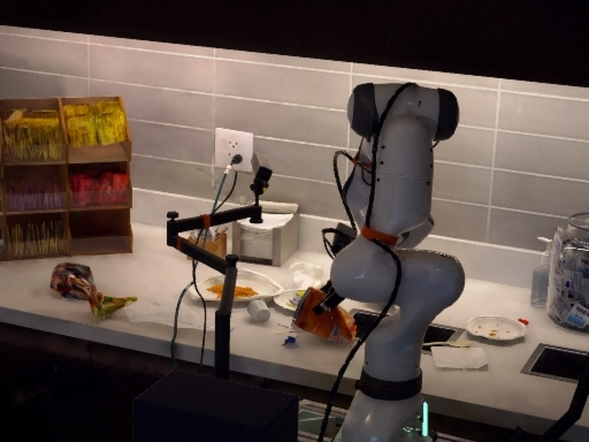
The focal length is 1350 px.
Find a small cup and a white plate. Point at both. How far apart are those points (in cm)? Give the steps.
Small cup: pixel (260, 315), depth ≈ 322.6 cm
White plate: pixel (512, 326), depth ≈ 324.9 cm
Offset across the image ≈ 60.7 cm
Depth offset = 324.9 - 322.6 = 2.3 cm
Straight-line distance = sqrt(offset across the image^2 + depth offset^2) = sqrt(60.7^2 + 2.3^2) = 60.7 cm
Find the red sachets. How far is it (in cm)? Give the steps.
Location: (115, 177)
Edge pixels: (70, 180), (127, 177)
Size in the image = sqrt((127 - 70)^2 + (180 - 177)^2) = 57 px
True size ≈ 15.6 cm
Depth = focal length * true size / size in the image = 1350 * 15.6 / 57 = 369.5 cm
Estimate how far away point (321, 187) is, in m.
3.701
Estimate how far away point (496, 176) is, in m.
3.492
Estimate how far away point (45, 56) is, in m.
3.946
